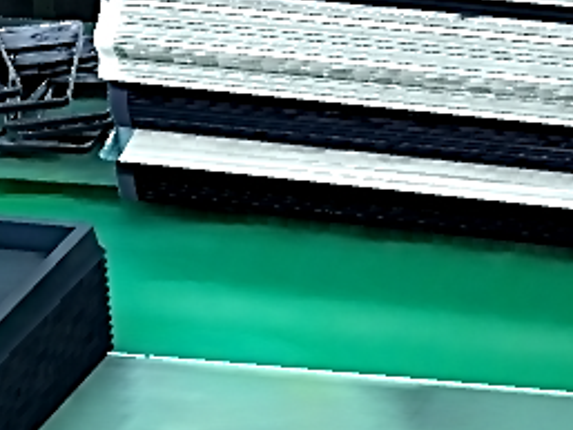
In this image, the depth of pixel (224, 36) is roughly 3.99 m.
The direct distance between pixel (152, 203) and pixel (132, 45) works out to 0.14 m.
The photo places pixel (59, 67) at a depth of 4.28 m.
